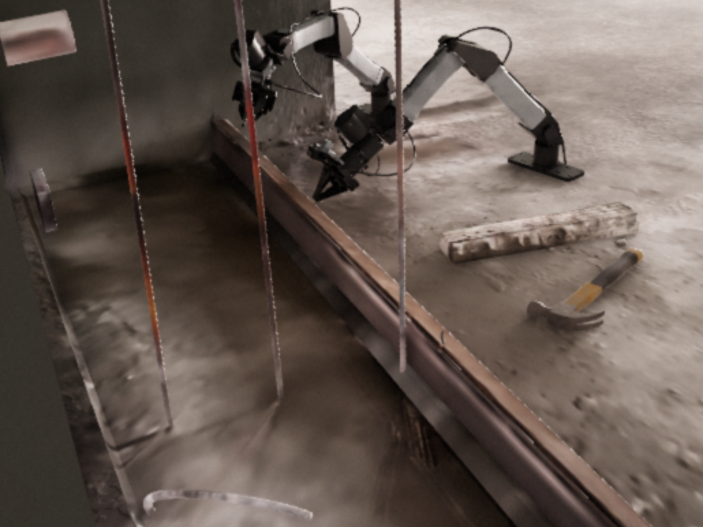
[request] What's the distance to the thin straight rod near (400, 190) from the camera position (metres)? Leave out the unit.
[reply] 1.42
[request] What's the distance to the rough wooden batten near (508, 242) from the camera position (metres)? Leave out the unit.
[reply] 1.97
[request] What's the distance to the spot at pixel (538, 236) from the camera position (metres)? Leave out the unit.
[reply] 1.98
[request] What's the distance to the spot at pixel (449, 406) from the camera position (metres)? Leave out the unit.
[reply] 1.46
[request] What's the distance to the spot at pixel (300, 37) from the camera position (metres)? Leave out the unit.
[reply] 2.35
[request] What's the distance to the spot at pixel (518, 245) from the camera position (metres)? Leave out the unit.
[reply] 1.97
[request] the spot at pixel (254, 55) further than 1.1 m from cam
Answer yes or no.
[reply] yes
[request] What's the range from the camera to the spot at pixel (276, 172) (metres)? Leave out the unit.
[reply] 2.17
